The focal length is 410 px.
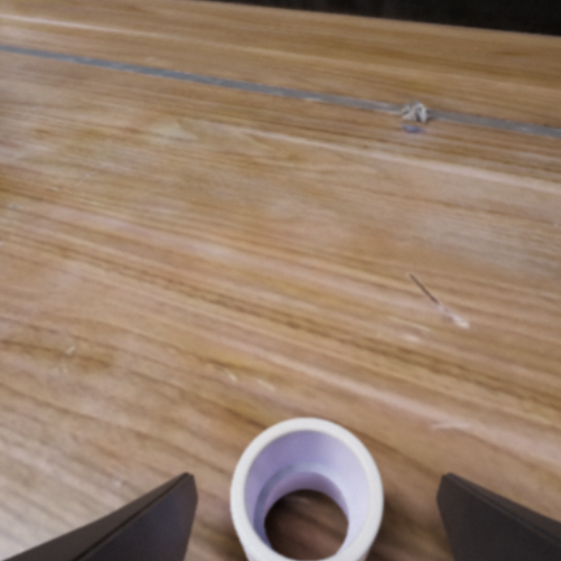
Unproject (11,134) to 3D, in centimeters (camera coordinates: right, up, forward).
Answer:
(-19.7, 10.7, 31.5)

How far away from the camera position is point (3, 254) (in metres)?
0.22

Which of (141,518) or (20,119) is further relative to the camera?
(20,119)

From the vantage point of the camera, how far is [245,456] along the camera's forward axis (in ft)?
0.31

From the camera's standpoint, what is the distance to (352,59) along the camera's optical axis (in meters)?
0.42

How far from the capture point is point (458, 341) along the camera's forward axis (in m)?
0.17

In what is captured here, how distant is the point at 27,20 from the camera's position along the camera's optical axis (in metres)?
0.55

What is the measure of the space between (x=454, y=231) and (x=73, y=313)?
7.61 inches

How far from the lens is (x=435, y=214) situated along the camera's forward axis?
0.752ft

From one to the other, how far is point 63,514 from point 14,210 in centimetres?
18.4

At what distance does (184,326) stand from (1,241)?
0.401 feet

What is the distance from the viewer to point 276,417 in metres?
0.15

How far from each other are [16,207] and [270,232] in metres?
0.15

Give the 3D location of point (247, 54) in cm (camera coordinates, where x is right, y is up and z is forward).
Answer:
(-3.3, 23.4, 43.4)

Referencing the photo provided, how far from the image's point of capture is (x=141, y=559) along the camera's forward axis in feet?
0.25

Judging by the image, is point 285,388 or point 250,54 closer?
point 285,388

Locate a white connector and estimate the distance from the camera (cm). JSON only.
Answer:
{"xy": [272, 474], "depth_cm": 11.0}

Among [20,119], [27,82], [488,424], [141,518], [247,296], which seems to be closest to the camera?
[141,518]
